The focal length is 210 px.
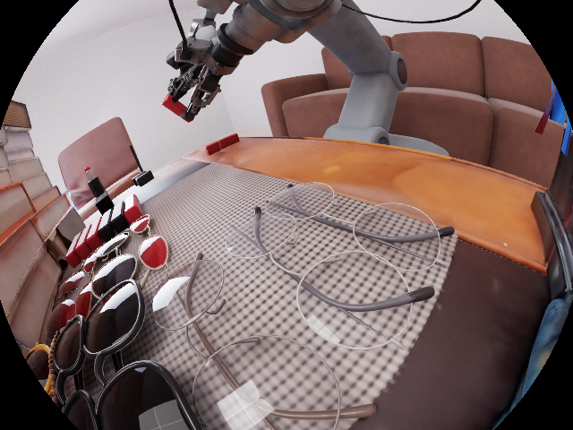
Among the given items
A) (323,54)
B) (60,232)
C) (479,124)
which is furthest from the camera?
(323,54)

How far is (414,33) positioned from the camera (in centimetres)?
82.0

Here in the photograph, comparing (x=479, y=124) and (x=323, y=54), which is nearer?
(x=479, y=124)

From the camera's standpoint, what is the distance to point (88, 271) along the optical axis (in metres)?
0.14

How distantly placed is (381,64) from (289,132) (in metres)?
1.02

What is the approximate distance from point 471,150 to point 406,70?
0.46 meters

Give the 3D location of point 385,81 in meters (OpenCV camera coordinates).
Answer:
(0.323, -0.433, 0.519)

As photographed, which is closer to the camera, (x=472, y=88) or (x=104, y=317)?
(x=104, y=317)

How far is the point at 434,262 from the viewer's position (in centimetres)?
8.2

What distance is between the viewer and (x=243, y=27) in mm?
175

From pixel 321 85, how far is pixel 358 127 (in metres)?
1.34

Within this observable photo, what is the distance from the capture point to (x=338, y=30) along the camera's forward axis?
0.38 m

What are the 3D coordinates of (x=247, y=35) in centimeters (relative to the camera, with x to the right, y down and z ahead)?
(-5.0, -23.0, 18.9)

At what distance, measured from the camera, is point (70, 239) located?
8.18 inches

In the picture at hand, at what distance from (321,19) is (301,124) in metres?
1.21

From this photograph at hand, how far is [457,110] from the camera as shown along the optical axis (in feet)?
1.90

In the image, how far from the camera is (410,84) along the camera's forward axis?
3.566 feet

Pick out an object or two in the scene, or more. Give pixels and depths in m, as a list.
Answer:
- large black sunglasses (158, 408): 0.038 m
- red oval sunglasses (152, 247): 0.144 m
- dark pink sunglasses (72, 305): 0.104 m
- clear glasses (297, 404): 0.045 m
